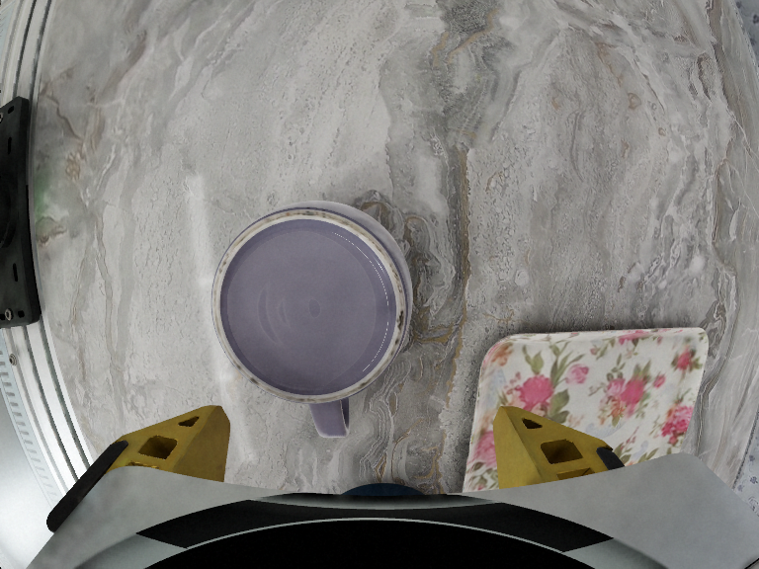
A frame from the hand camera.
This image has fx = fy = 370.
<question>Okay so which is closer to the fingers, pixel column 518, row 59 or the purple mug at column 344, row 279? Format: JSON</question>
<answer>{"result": "purple mug at column 344, row 279"}</answer>
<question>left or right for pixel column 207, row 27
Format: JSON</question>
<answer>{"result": "left"}</answer>
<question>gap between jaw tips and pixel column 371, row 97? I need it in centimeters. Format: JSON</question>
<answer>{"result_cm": 17.9}</answer>
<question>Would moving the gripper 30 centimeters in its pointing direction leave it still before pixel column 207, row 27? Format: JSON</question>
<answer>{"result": false}</answer>
